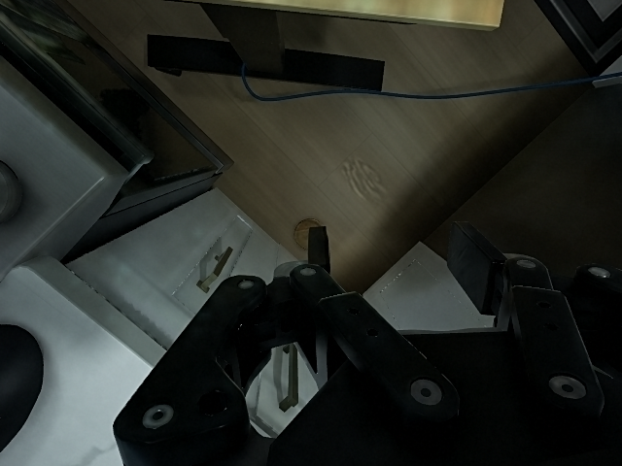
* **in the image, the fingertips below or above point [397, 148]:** below
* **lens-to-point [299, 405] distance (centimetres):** 48
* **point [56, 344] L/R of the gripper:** left
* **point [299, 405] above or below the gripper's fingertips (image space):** below
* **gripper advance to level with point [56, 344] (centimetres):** 9
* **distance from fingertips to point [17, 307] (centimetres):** 29
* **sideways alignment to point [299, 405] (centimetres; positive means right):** -4
